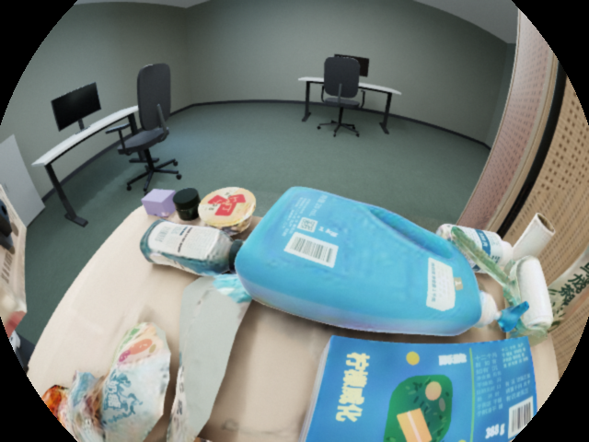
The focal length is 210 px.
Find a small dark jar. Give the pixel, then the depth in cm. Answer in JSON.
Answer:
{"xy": [186, 201], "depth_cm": 25.9}

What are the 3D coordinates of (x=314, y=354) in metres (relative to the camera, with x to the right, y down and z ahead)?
(0.017, 0.115, 0.157)

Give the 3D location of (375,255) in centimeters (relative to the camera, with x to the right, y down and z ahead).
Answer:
(6.0, 2.6, 15.0)

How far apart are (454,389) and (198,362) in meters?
0.180

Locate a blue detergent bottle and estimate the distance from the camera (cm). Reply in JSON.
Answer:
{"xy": [414, 269], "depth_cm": 13.9}

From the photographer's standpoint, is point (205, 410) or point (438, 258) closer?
point (205, 410)

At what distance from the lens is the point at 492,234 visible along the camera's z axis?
0.195 meters

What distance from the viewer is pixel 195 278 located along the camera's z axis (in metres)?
0.211

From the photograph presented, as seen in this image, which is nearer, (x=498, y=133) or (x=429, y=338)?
(x=429, y=338)

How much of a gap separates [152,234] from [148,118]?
1.709m

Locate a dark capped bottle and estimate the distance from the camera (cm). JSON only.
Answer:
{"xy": [167, 238], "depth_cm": 20.2}

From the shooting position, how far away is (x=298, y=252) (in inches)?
5.95

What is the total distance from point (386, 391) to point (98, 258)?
36.9 centimetres

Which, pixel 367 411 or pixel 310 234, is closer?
pixel 367 411

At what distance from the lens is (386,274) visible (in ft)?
0.447

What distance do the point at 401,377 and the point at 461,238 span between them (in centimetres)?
16.4

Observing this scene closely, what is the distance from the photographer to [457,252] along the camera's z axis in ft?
0.518

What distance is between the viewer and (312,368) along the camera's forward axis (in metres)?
0.148

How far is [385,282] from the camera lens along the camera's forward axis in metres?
0.132

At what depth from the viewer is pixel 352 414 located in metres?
0.083
